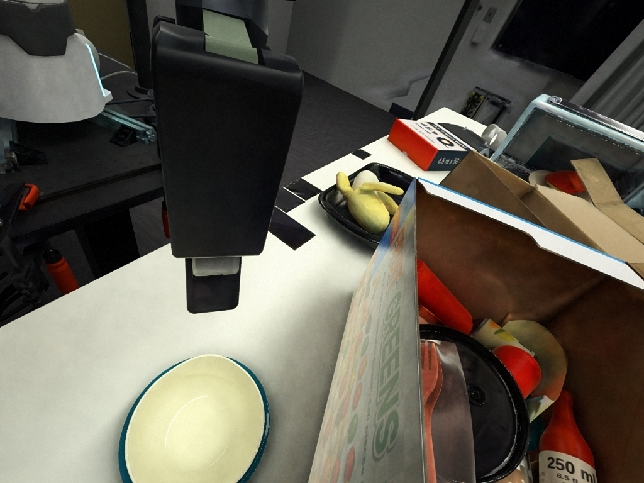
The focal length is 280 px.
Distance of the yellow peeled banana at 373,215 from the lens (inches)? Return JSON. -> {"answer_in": 16}
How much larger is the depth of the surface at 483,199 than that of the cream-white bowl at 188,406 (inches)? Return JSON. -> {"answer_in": 7}
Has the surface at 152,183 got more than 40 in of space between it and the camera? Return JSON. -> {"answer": false}
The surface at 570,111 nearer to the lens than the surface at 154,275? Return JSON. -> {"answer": false}
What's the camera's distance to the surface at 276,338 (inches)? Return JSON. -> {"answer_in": 11}
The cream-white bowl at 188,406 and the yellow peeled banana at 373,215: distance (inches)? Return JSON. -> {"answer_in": 12}
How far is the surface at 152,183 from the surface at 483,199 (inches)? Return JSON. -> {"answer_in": 20}
